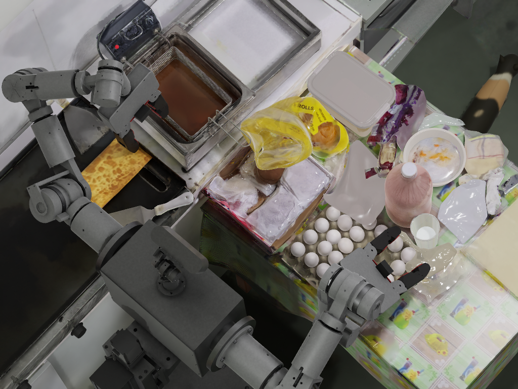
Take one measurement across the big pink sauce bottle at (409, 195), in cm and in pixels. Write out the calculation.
Real size ≈ 12.8 cm
Edges: (385, 195), (431, 195)
Size in pixels = 431 - 385 = 46 px
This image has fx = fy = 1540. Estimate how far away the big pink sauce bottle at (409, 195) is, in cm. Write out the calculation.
Distance from the camera = focal length · real size / size in pixels = 1540 · 12.8 / 46 = 428.5 cm
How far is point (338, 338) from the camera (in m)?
3.65
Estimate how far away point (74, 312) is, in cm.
416.0
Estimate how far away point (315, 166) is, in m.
4.44
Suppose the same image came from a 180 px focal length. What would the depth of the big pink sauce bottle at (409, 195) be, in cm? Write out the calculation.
Distance from the camera = focal length · real size / size in pixels = 180 · 12.8 / 46 = 50.1 cm
